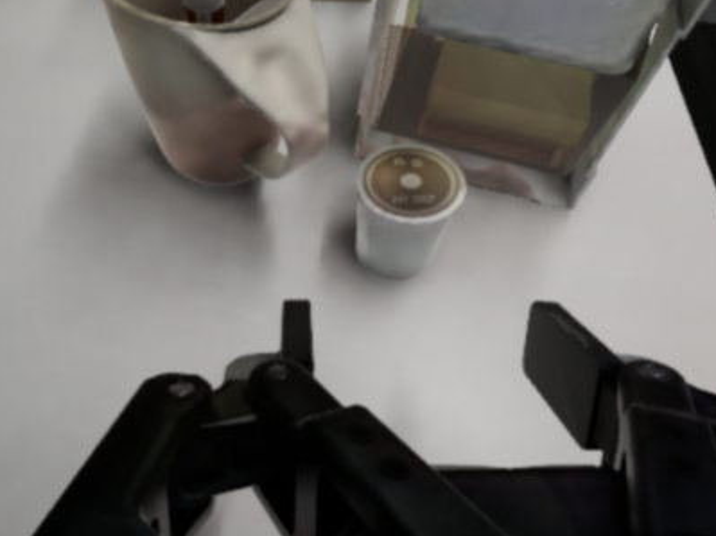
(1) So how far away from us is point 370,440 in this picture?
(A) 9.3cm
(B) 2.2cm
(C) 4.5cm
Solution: A
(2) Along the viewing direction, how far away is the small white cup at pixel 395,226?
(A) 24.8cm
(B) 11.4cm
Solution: A
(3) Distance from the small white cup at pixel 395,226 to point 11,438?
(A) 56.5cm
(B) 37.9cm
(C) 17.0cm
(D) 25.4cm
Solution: C
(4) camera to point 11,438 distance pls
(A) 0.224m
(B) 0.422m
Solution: A
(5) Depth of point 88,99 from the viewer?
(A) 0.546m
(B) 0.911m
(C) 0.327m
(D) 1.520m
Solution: C
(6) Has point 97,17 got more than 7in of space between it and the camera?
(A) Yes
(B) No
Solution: A
